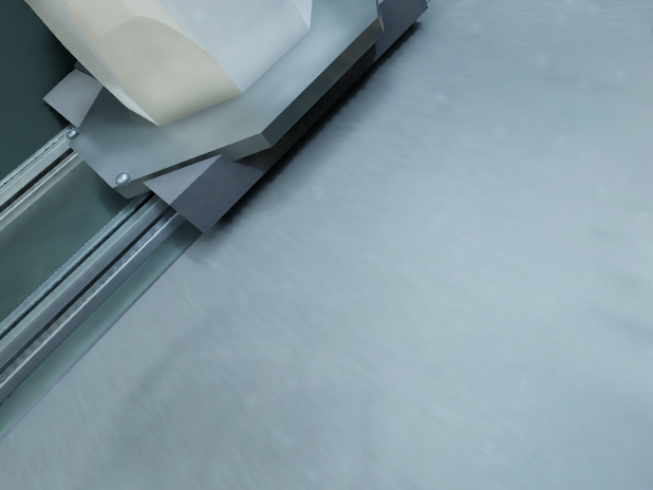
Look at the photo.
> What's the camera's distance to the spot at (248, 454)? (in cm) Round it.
15 cm from the camera.
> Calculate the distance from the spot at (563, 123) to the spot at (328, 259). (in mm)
~116 mm
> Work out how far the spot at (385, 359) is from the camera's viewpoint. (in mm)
Maybe 147 mm.
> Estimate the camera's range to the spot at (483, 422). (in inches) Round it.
That's 5 in.
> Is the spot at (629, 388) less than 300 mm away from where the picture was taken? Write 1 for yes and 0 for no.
1
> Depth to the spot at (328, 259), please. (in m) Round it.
Maybe 0.18 m.
